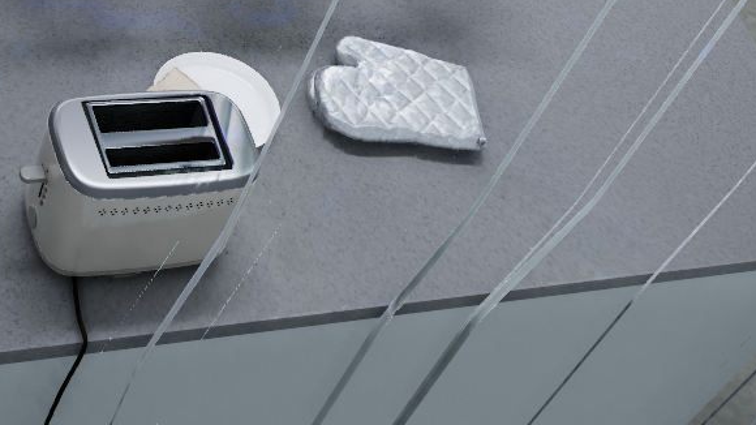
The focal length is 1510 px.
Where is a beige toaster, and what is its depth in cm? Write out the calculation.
Pixel: (94, 189)
Opposite edges: (134, 91), (146, 270)
Size in pixels = √((146 - 134)² + (270 - 91)²) = 179 px
Actual size ≈ 23.1 cm
Depth = focal length · actual size / size in pixels = 1510 · 23.1 / 179 = 194.9 cm
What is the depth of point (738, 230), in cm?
242.2
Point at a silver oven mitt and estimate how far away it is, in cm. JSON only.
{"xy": [415, 99], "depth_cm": 228.9}
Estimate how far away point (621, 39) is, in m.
2.63
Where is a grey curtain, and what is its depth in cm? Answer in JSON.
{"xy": [437, 369], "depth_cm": 223.8}
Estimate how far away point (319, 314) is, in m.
2.01
